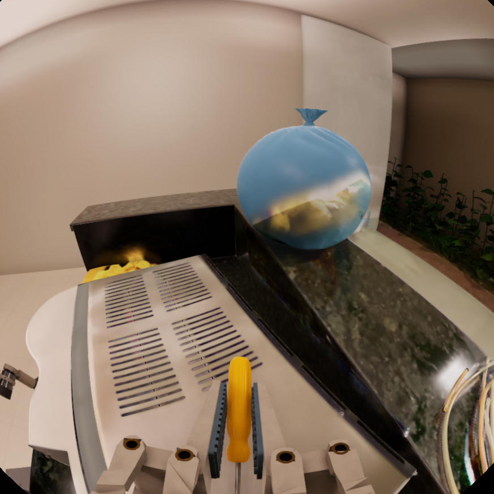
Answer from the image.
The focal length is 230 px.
the blue inflated bag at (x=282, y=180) side relative to gripper (left/right): right
remaining stroke from the jaw tips to the blue inflated bag: 26 cm
